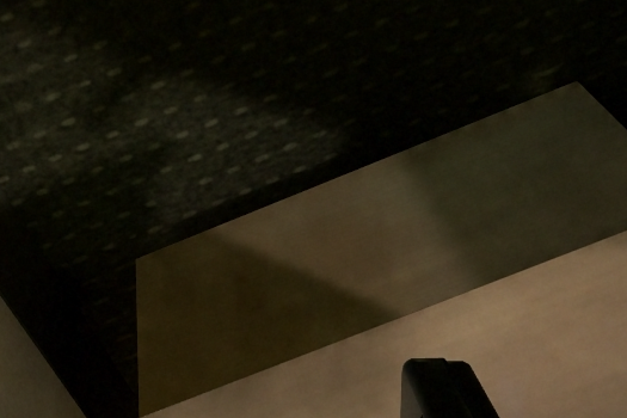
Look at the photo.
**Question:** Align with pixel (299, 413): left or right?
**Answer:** Left for pixel (299, 413).

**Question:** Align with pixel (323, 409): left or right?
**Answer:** Left for pixel (323, 409).

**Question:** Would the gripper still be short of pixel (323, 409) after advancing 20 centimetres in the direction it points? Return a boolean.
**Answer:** false

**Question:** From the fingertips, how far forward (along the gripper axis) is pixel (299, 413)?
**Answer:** 7.8 centimetres from the fingertips.

